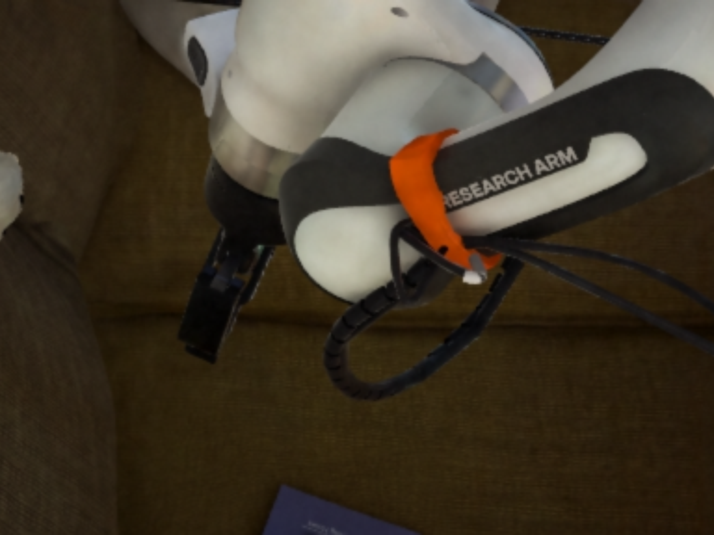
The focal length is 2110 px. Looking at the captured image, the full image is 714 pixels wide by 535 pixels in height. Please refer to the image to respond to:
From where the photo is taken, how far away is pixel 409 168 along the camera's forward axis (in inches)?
39.98

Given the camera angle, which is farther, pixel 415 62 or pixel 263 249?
pixel 263 249

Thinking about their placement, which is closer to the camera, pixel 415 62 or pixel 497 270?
pixel 415 62

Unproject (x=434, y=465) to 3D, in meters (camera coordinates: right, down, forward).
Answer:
(0.063, 0.162, 1.724)

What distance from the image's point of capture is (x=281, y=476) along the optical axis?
1715mm

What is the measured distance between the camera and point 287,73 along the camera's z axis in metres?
1.122

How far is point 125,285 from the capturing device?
1.775 m

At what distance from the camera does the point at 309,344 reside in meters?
1.772

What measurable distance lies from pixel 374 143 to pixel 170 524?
708mm

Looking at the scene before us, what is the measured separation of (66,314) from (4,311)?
149mm

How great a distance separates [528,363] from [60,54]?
0.476 meters

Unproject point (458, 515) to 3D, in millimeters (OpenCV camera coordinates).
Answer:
(82, 201, 1706)

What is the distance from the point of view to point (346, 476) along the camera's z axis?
1.716 m

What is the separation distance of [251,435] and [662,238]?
39.9 centimetres

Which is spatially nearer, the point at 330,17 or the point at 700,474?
the point at 330,17

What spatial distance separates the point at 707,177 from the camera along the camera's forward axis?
185.5 centimetres

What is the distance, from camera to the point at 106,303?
177.7 cm

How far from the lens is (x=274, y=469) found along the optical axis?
1717 millimetres

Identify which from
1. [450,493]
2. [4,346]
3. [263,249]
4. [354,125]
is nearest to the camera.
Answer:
[354,125]

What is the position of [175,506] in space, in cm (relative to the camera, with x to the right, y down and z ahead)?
(-14.6, 19.3, 169.9)

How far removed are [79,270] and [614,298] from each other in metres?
0.837

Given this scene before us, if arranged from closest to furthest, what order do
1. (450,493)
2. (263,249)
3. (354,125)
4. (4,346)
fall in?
1. (354,125)
2. (263,249)
3. (4,346)
4. (450,493)

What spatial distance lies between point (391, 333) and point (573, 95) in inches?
32.29
